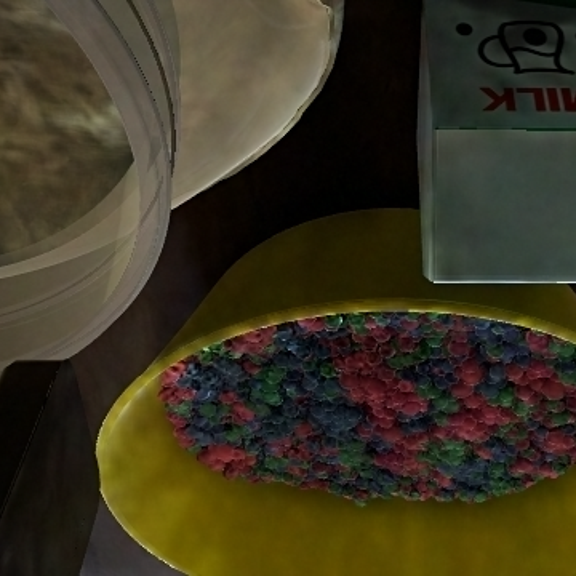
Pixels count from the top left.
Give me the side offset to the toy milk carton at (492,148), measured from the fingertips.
1.7cm to the right
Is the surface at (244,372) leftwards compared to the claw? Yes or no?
yes
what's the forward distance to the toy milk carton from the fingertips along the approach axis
around 11.4cm
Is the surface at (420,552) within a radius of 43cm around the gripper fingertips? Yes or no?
yes
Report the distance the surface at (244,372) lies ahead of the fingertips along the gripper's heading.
around 15.9cm
